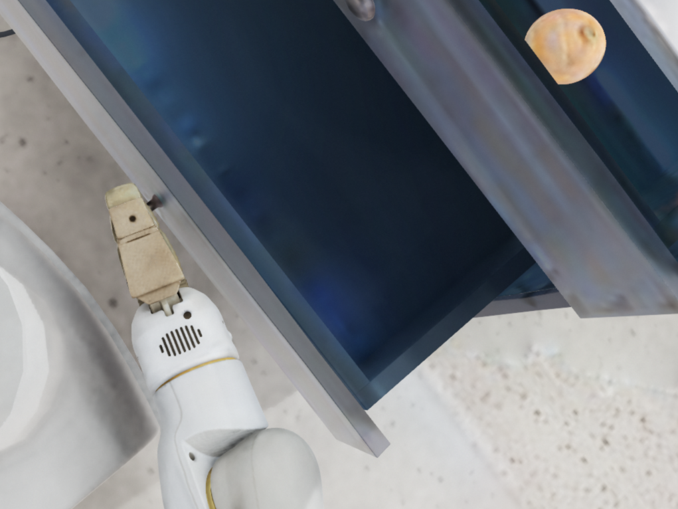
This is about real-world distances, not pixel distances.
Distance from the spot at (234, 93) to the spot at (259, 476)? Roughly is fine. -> ~39 cm
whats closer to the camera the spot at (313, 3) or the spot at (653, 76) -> The spot at (653, 76) is in front.
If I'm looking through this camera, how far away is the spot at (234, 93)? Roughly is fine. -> Close to 89 cm.
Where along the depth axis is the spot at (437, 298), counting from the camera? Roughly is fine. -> Looks like 91 cm.
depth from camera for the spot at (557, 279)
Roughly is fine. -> The spot at (557, 279) sits about 70 cm away.
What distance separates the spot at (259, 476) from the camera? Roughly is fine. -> The camera is 69 cm from the spot at (259, 476).
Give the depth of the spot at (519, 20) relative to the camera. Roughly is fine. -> It's roughly 71 cm from the lens.
